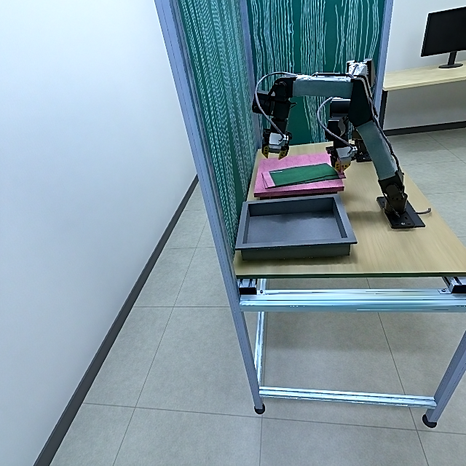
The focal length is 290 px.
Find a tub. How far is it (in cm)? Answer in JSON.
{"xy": [287, 228], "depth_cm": 103.6}
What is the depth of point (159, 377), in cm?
146.0
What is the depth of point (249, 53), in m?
1.51
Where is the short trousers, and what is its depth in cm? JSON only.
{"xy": [314, 175], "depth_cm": 117.8}
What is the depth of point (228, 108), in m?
0.97
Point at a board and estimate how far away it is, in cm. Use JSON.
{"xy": [303, 159], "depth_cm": 135.4}
